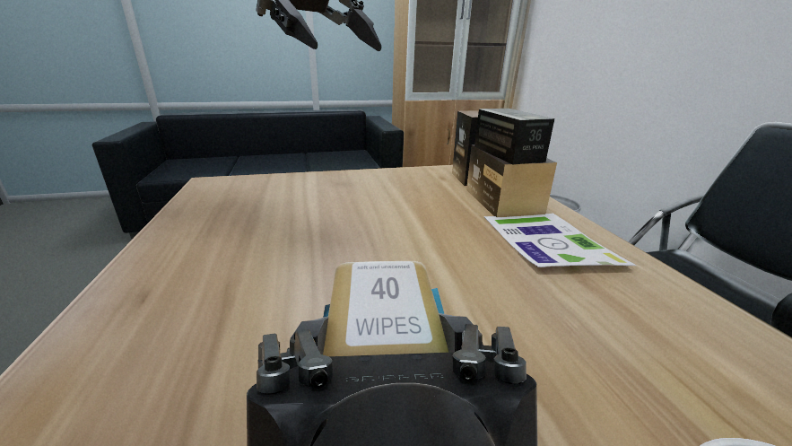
Question: left/right + up/down from the gripper axis to the box seen at (x=524, y=131)
Reply in plain English.
Answer: 241 millimetres right and 209 millimetres up in the tool frame.

Question: left/right + up/down from the gripper axis to the white printed leaflet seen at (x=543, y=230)
Reply in plain English.
Answer: 282 millimetres right and 49 millimetres up in the tool frame.

Question: How far ahead, along the approach direction, is the white printed leaflet from the gripper fingers? Reply in plain English.
Answer: Estimated 331 millimetres.

Question: Tool tip moves 700 millimetres along its heading. Still short of the box seen at (x=524, y=131) afterwards? Answer yes or no.
Answer: no

